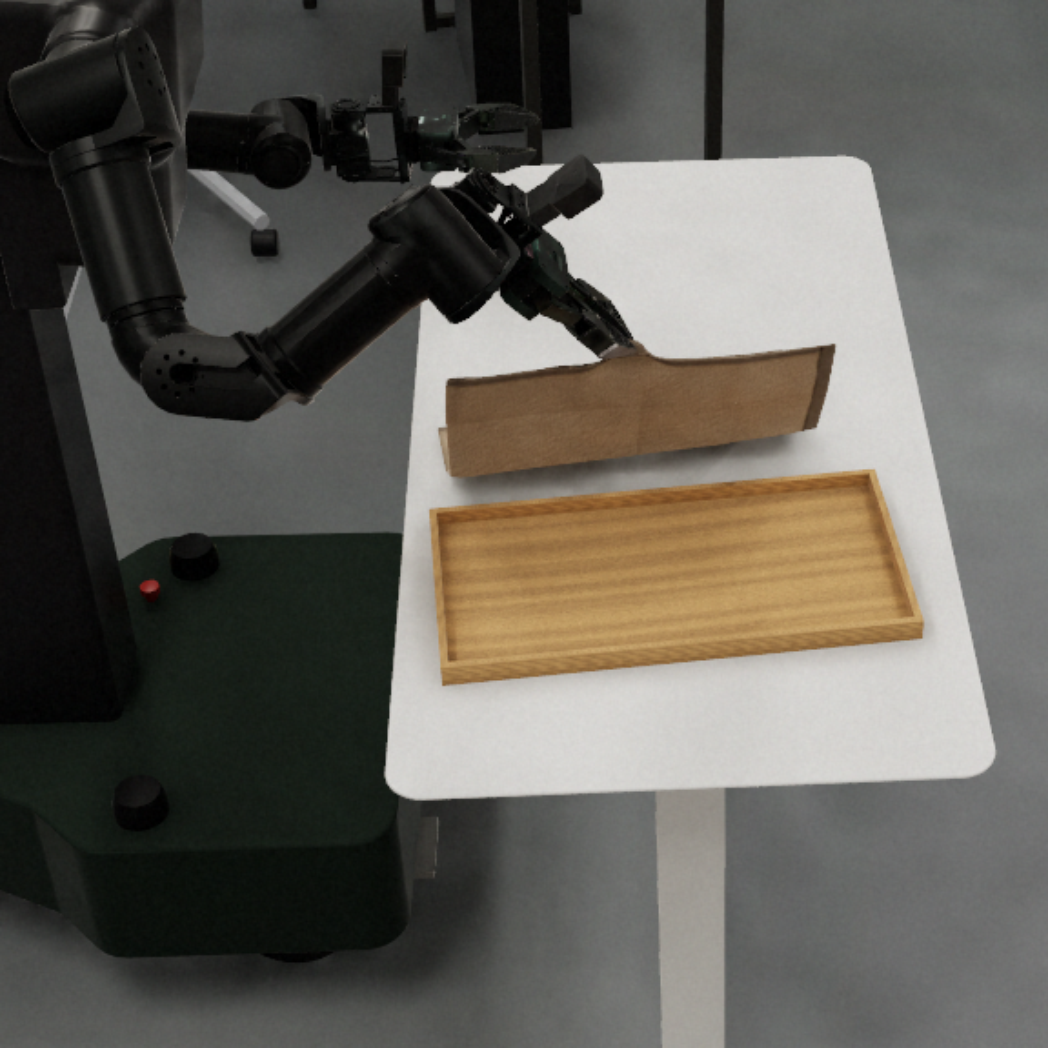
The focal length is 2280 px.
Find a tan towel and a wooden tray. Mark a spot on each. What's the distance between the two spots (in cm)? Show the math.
Tan towel: pixel (623, 408), depth ≈ 247.0 cm
Wooden tray: pixel (473, 672), depth ≈ 231.7 cm
Gap across the image ≈ 31.3 cm
Depth gap = 247.0 − 231.7 = 15.3 cm
Distance = √(gap across the image² + depth gap²) = √(31.3² + 15.3²) = 34.8 cm
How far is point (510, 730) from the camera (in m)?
2.272
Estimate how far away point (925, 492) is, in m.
2.564
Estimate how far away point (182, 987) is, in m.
3.017
